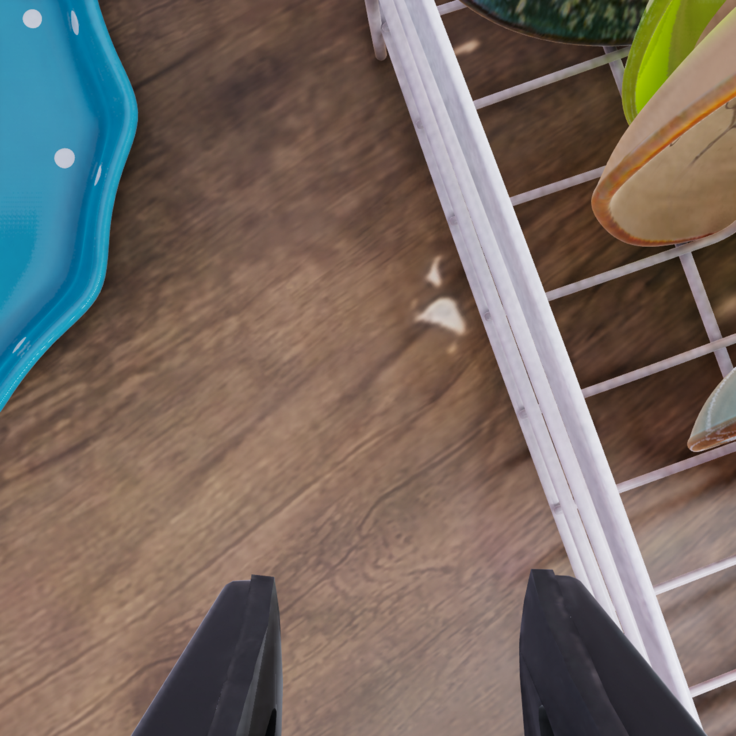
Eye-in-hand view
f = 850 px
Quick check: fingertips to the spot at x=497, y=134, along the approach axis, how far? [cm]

19.9cm

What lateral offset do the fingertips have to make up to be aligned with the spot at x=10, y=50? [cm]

Left: 10.9cm

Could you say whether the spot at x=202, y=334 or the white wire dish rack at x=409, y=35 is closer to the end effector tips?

The white wire dish rack

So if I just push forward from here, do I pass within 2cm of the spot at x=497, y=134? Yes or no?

No

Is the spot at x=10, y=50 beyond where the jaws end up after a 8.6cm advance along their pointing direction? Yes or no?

Yes

